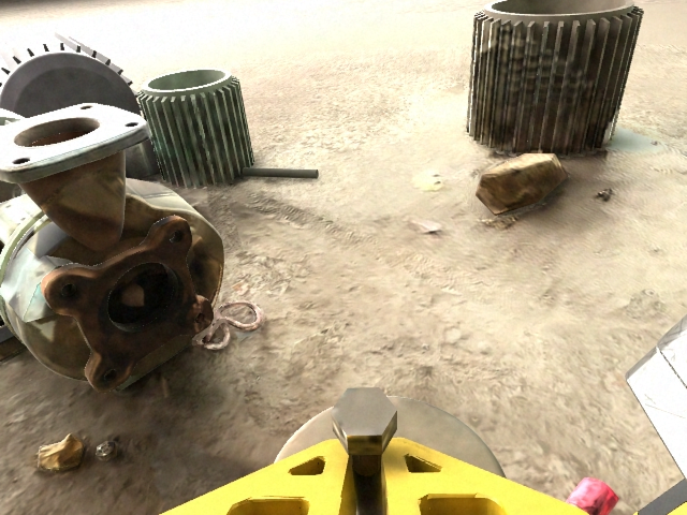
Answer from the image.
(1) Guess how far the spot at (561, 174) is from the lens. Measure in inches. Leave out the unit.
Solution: 40.4
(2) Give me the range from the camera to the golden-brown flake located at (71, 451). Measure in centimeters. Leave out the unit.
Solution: 54.6
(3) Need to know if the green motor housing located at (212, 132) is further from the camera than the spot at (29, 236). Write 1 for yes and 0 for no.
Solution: 1
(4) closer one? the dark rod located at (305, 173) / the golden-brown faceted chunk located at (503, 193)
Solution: golden-brown faceted chunk
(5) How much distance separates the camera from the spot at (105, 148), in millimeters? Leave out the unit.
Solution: 443
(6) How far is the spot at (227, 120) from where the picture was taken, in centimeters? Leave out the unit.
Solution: 109.6
